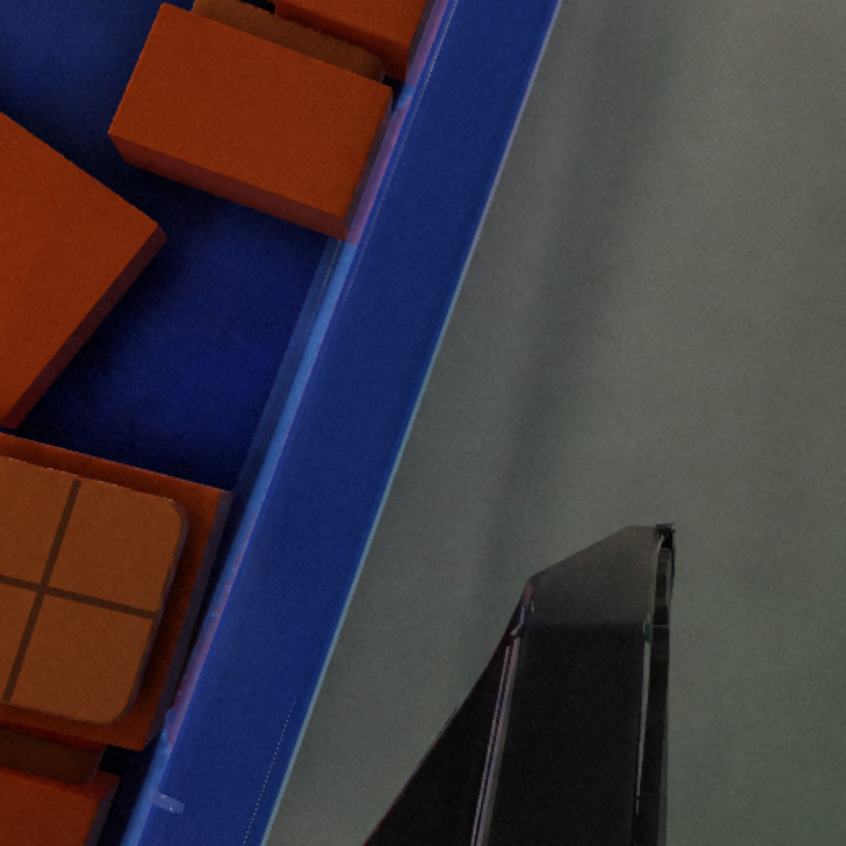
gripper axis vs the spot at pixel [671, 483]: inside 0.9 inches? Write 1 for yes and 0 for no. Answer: 0
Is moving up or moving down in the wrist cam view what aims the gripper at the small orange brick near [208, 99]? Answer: Up
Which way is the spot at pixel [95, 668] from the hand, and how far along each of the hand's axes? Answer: Left: 3.0 inches / down: 1.7 inches / forward: 1.5 inches
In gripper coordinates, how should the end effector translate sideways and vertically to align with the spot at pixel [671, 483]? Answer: Left: 0.4 inches / down: 1.9 inches
